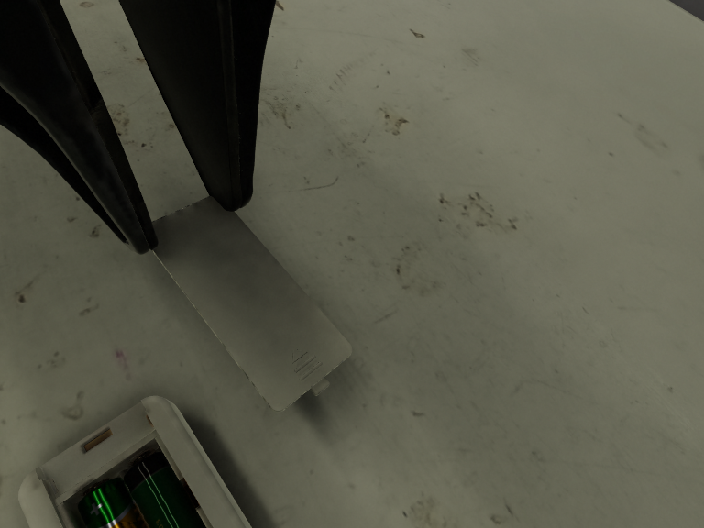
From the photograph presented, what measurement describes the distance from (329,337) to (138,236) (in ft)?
0.164

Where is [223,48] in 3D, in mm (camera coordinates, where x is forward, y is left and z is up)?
(74, 24, 40)

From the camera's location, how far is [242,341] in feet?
0.306

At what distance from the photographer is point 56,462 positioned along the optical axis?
9.6 centimetres

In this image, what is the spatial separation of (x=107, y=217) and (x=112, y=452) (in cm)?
5.8

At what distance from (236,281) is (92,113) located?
48 mm

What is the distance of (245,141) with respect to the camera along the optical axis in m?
0.093

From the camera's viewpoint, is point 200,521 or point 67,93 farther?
point 200,521

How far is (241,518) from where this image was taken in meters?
0.095

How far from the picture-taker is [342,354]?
97 mm

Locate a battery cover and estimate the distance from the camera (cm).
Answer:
[286,324], 9.8 cm

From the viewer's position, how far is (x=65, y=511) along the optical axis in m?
0.090

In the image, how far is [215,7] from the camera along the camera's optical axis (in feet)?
0.225

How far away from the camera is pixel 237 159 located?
95 millimetres

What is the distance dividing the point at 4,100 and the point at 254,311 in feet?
0.224

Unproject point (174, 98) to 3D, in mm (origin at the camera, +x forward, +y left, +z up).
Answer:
(100, 45, 42)

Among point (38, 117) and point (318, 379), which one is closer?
point (38, 117)
